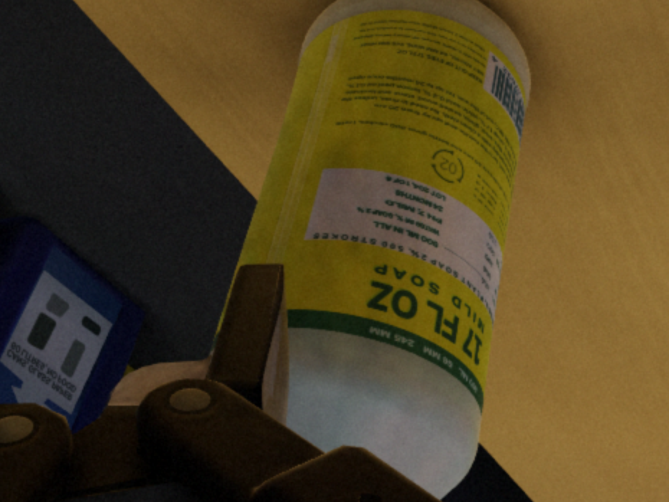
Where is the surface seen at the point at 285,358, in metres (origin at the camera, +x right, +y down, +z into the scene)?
(-0.007, 0.015, 0.144)

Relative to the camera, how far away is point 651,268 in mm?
382

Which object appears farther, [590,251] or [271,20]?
[590,251]

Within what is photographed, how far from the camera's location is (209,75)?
1.118 feet

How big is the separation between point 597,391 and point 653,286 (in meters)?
0.098

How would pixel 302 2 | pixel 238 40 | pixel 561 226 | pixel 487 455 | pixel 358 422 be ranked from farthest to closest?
pixel 487 455 → pixel 561 226 → pixel 238 40 → pixel 302 2 → pixel 358 422

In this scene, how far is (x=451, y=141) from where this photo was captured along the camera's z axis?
256mm

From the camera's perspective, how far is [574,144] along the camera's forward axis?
1.087 ft

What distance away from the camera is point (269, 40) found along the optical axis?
320 millimetres

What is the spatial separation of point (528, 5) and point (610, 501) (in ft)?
1.252

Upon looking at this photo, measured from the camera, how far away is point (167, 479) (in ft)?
0.364

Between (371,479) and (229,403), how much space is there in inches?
0.97

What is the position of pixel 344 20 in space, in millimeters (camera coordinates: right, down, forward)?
(3, -63, 281)

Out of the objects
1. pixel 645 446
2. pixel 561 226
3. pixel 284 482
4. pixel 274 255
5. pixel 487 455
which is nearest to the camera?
pixel 284 482

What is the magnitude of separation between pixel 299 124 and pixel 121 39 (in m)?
0.097

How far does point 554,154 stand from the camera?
33.8 centimetres

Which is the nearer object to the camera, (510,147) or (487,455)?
(510,147)

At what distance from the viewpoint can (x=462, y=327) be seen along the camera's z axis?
23.8 cm

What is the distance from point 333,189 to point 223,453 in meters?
0.146

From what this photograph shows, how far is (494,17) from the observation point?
0.281 metres

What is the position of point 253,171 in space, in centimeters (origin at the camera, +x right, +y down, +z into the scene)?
(-3.0, -3.0, 38.3)

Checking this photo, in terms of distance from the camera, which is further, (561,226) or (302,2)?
(561,226)

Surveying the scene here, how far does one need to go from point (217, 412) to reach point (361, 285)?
12.0 cm
